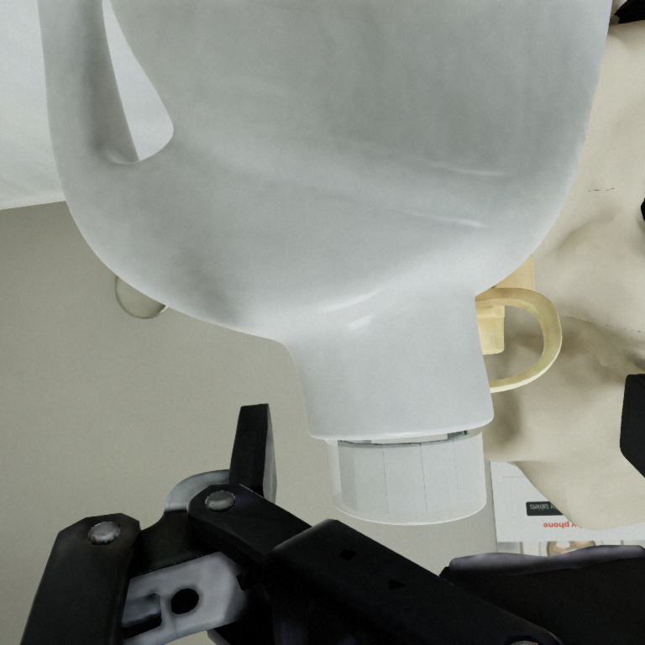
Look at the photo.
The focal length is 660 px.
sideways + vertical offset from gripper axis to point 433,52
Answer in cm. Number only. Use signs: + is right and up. [-0.3, 8.7]
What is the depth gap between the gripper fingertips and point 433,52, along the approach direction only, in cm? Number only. 0.9
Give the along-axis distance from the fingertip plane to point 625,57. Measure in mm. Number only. 149
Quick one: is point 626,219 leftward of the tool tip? nope
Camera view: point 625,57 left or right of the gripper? right
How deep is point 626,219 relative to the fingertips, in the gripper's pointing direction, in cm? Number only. 18.9
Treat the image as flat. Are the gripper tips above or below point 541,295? below
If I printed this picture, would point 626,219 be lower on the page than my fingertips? nope
